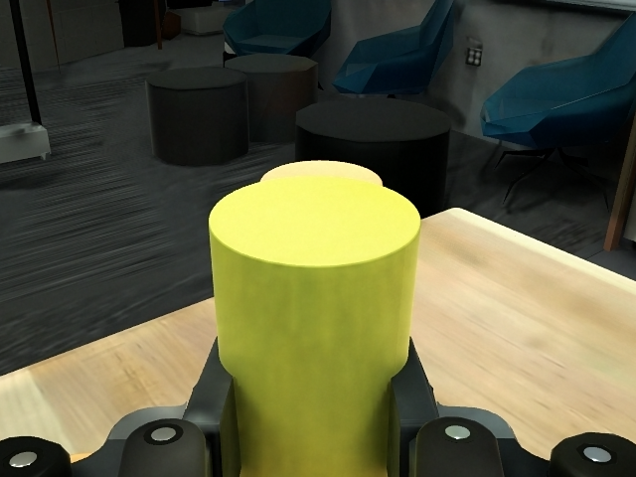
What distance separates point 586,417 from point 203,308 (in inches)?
9.12

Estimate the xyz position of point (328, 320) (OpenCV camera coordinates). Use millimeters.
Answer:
(2, 13, 105)

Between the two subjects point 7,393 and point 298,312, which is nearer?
point 298,312

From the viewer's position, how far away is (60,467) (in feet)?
0.294

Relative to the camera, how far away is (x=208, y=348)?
37.5 centimetres

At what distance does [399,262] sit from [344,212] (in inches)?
0.64

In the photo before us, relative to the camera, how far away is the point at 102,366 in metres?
0.361

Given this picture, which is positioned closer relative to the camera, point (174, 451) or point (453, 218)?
point (174, 451)

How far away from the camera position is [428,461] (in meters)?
0.089

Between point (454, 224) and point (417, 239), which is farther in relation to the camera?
point (454, 224)

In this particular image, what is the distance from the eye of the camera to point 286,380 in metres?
0.110

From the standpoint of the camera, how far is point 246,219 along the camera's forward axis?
11.4 centimetres

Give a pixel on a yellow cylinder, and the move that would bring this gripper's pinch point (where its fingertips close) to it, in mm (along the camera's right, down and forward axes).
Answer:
[295,251], offset (-3, -28, -39)

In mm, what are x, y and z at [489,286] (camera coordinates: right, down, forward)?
(116, 33, 437)

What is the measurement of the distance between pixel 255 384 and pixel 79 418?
24.4 centimetres

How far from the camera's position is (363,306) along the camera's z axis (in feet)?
0.345

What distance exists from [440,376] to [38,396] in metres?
0.215

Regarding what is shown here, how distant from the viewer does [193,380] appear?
1.148 ft
